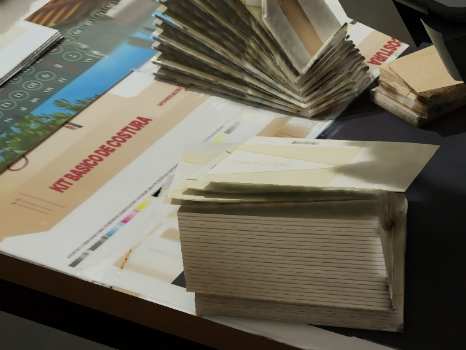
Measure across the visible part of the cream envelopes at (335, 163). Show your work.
Real size ~ 17.6 cm
Endpoints: (223, 159), (423, 167)
Size in the image = sqrt((423 - 223)**2 + (167 - 159)**2) = 200 px
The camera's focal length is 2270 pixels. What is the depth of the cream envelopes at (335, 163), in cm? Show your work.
Depth = focal length * real size / size in the image = 2270 * 17.6 / 200 = 199.8 cm
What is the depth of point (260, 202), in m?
1.895
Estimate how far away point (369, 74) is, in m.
2.274
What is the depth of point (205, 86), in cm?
226.9
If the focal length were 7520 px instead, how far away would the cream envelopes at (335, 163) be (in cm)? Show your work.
Depth = focal length * real size / size in the image = 7520 * 17.6 / 200 = 661.8 cm
